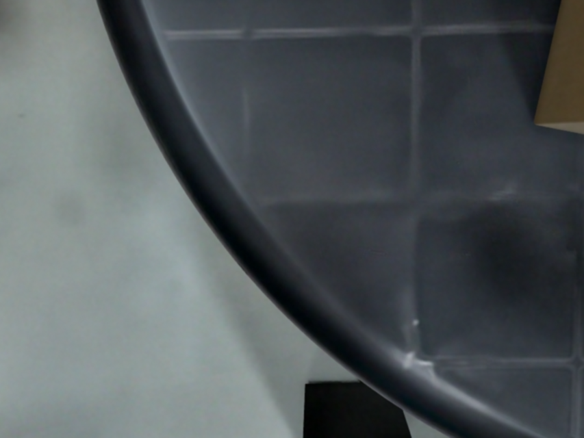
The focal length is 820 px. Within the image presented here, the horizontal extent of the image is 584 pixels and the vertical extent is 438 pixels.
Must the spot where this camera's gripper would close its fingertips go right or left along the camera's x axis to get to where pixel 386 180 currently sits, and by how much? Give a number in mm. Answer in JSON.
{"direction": "right", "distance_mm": 59}

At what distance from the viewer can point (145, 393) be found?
1.23 meters

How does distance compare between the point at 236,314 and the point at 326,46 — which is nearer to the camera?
the point at 326,46

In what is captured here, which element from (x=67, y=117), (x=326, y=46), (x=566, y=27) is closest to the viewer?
(x=566, y=27)

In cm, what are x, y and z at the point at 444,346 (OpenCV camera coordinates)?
(9.5, 7.9, 50.7)

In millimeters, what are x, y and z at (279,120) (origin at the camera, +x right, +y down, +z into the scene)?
(-7, -60, 496)

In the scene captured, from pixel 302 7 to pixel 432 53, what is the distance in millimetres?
82

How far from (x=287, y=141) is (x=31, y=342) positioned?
2.808ft

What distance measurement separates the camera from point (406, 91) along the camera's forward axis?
49.2cm

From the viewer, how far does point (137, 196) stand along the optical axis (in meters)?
1.20

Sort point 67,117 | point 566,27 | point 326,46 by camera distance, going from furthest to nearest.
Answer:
point 67,117 > point 326,46 > point 566,27

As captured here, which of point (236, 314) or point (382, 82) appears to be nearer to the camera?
point (382, 82)

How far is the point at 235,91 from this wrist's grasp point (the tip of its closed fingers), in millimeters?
385

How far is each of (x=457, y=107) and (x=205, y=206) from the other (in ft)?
0.55

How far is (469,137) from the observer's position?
0.49 meters

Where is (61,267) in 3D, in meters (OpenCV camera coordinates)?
(-0.341, 0.072, 1.212)

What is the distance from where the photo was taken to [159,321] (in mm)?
1216

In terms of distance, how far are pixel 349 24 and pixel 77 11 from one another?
788 mm

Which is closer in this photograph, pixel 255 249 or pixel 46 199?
pixel 255 249

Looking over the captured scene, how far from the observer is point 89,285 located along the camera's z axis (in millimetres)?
1214

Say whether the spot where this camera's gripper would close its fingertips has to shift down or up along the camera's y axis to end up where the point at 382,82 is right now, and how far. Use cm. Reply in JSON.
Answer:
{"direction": "up", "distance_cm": 9.5}

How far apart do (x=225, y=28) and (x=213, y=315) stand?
770mm

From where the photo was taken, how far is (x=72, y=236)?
3.961 ft

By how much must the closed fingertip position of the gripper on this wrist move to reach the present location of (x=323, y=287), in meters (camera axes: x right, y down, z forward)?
(0.021, 0.030, 0.383)

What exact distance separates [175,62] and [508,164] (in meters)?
0.21

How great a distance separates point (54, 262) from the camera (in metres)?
1.21

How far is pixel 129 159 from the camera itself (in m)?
1.19
